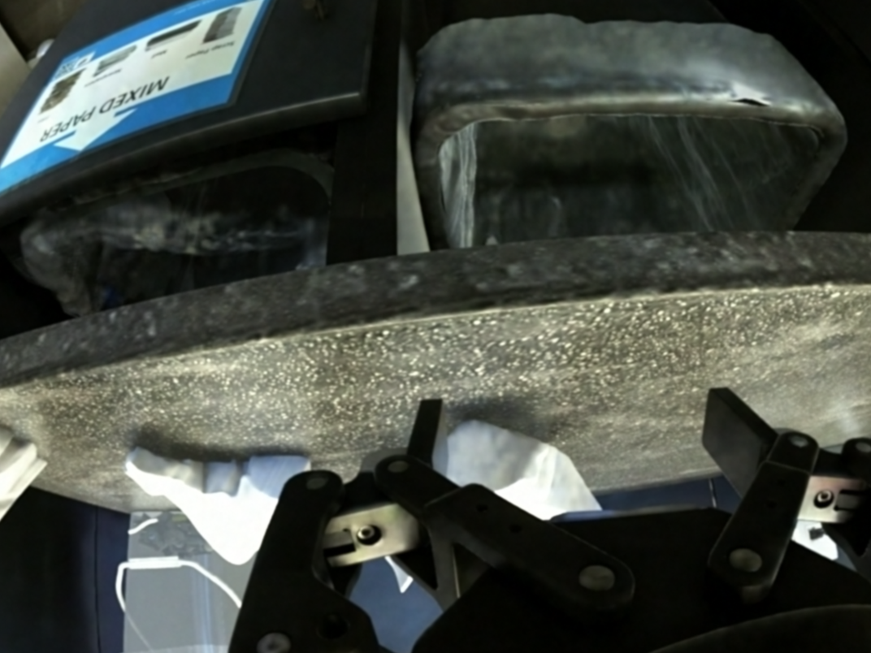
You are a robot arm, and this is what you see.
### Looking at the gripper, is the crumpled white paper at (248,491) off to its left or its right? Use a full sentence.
Compared with the jaws, the crumpled white paper at (248,491) is off to the left.

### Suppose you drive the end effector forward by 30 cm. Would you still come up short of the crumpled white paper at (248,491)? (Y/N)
N

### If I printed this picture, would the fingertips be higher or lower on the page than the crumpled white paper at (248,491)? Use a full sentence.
In the picture, the fingertips appear higher than the crumpled white paper at (248,491).

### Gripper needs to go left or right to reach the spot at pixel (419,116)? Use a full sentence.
With respect to the fingers, the spot at pixel (419,116) is located on the left.

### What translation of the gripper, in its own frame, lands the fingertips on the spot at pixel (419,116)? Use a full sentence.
Move the gripper 7.7 cm left, 12.5 cm up and 24.1 cm forward.

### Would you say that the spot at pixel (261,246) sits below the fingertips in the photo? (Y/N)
N.

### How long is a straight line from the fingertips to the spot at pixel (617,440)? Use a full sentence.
The distance from the fingertips to the spot at pixel (617,440) is 29.3 cm.

